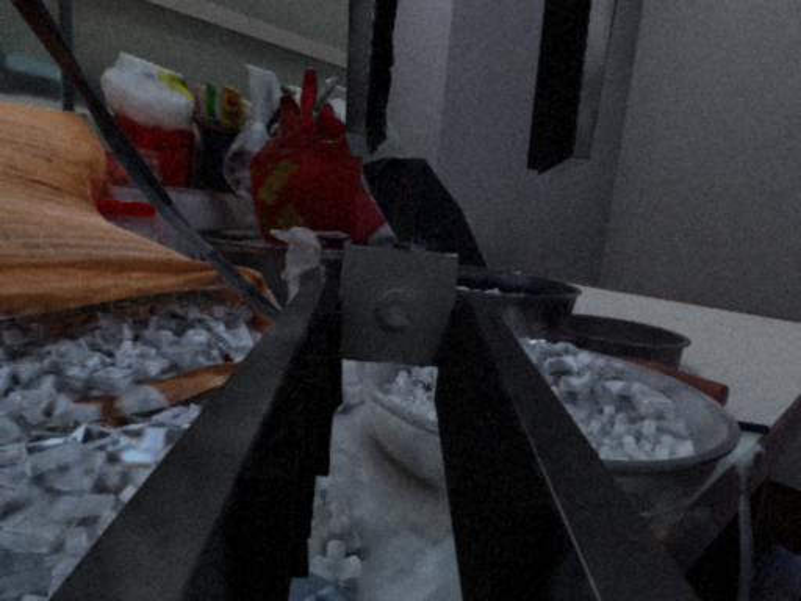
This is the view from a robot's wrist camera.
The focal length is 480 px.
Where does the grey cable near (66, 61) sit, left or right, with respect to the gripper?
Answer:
left
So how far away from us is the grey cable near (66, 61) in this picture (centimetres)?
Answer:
22.4
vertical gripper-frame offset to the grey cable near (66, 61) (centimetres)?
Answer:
6.6 up
